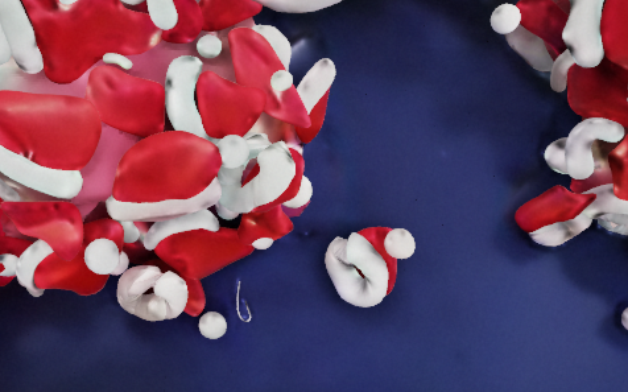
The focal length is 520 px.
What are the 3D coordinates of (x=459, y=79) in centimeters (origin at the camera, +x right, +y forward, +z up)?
(8.9, 32.1, 7.2)

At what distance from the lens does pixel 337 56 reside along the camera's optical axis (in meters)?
0.317

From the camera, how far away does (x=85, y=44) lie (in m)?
0.269

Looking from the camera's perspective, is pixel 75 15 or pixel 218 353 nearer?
pixel 75 15

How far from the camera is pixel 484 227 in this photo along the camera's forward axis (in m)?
0.325

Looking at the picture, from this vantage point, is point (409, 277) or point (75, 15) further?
point (409, 277)

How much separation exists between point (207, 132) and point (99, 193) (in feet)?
0.197

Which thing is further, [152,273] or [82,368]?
[82,368]

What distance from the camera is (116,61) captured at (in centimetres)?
26.4

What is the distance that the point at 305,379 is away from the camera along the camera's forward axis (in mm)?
324

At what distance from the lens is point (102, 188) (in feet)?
0.800

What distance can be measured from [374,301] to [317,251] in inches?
1.77

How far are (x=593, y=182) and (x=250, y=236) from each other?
20.7 centimetres

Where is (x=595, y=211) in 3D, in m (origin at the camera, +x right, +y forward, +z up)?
(0.161, 0.314, -0.008)

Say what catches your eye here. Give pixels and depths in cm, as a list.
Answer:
- little hat (177, 185): 24.1 cm

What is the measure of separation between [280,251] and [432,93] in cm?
13.4

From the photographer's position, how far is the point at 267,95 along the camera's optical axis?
0.891 feet

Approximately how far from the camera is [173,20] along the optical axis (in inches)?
10.71
